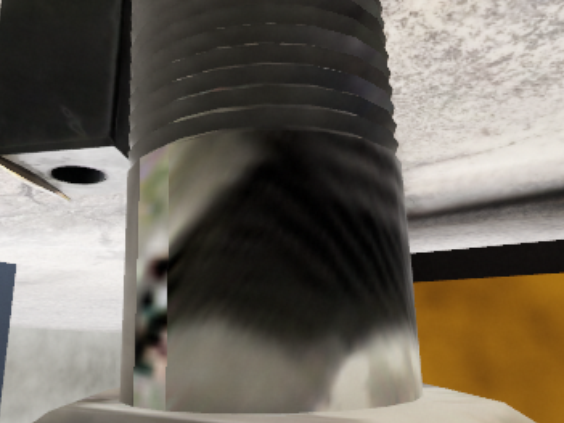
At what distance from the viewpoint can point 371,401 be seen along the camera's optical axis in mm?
66

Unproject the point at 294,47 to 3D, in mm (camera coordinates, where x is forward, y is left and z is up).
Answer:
(75, -2, 23)

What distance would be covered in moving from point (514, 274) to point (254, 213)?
6.295 feet

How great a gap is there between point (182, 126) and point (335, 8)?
1.16 inches

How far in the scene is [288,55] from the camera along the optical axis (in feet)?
0.247

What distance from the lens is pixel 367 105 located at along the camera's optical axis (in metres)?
0.079

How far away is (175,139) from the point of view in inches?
3.00

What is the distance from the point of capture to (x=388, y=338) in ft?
0.231

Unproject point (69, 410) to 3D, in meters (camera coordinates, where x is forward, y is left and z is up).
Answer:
(0.066, 0.027, -0.026)

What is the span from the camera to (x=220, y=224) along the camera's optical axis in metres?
0.068

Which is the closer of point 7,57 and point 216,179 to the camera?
point 216,179

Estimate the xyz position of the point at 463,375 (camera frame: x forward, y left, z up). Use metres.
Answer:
(1.723, -0.561, -0.512)

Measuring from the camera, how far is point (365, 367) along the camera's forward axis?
0.067 metres

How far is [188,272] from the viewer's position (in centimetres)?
6.8

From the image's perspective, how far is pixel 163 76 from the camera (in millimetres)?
79

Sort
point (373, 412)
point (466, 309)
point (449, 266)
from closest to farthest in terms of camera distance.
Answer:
point (373, 412), point (466, 309), point (449, 266)

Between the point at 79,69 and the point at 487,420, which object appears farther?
the point at 79,69

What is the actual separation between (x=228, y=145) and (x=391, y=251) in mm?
27

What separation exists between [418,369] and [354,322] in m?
0.017

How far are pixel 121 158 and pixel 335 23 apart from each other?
0.466 m

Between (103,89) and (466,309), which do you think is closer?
(103,89)

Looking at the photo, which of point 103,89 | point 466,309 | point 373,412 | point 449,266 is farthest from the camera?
point 449,266

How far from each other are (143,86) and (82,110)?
17.86 inches
